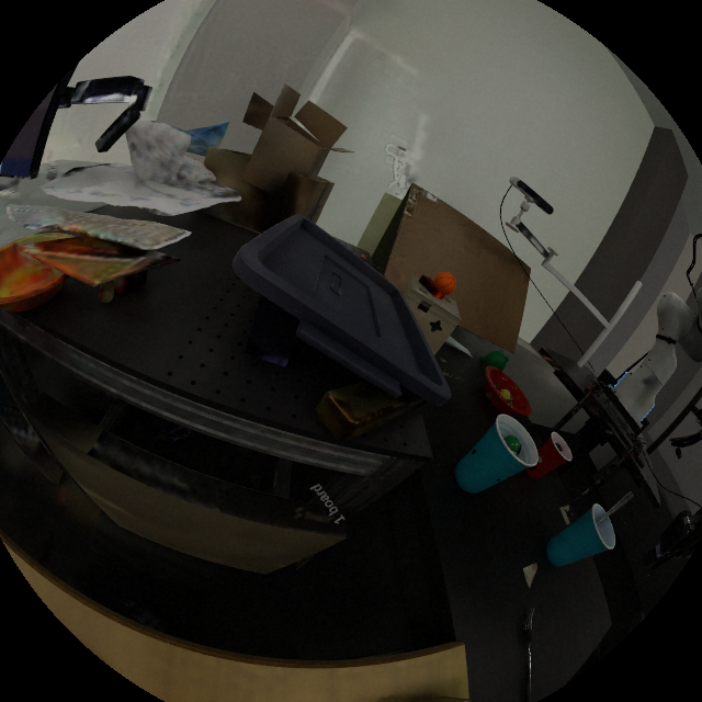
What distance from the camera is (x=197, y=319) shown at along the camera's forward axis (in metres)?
0.28

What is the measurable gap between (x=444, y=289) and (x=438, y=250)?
9.25 inches

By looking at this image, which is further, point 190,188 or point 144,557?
point 144,557

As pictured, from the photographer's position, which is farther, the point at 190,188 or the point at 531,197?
the point at 531,197

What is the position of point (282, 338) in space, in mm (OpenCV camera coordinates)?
(-70, -13, 272)

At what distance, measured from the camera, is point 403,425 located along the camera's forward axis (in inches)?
12.16

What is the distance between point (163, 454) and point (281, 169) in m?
1.01

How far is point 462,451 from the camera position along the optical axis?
1.450 feet

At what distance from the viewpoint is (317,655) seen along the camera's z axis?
0.48 meters

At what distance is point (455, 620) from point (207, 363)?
0.41m

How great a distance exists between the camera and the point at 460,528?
309 mm

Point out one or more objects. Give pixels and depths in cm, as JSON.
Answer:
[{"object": "bin lid", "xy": [312, 286], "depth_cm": 29.4}, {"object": "red cup", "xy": [551, 451], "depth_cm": 42.6}, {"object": "big carton", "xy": [276, 170], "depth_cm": 48.7}, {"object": "blue cup", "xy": [491, 461], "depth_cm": 32.5}]

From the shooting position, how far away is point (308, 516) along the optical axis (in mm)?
327

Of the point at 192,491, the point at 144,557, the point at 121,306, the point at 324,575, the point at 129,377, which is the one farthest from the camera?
the point at 324,575

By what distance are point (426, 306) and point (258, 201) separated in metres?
0.46

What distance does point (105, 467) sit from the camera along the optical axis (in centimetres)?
23.8

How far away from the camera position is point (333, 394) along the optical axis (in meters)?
0.25

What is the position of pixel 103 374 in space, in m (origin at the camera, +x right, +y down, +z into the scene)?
(-0.252, 0.024, 0.198)
